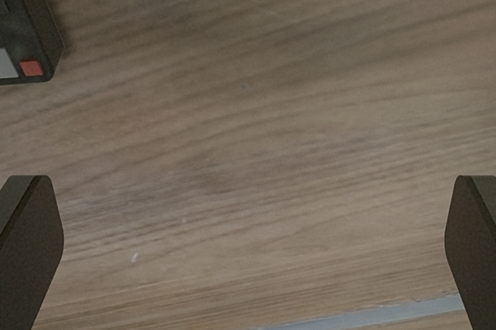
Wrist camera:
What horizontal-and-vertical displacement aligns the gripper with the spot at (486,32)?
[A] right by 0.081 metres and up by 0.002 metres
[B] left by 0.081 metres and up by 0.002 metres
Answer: A
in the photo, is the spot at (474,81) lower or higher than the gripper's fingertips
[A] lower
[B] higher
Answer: B
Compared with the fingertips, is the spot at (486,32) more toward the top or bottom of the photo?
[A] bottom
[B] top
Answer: B
